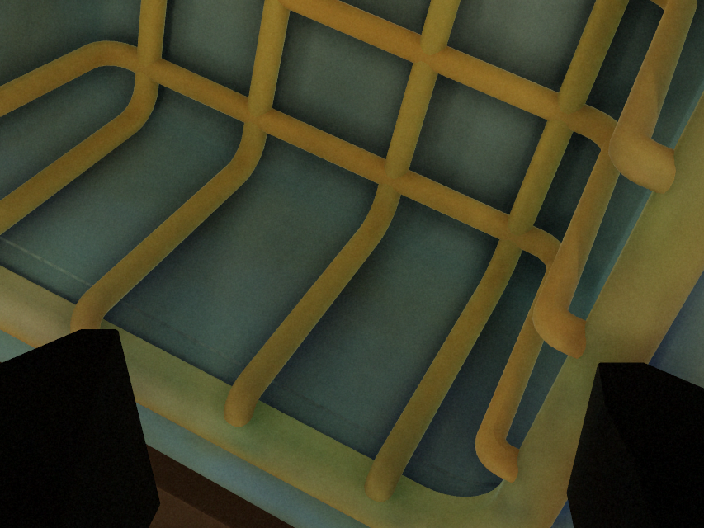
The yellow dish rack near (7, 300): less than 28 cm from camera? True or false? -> True.
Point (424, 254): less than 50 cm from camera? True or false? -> True.
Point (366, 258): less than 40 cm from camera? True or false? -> True.
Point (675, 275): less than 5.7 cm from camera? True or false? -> False.
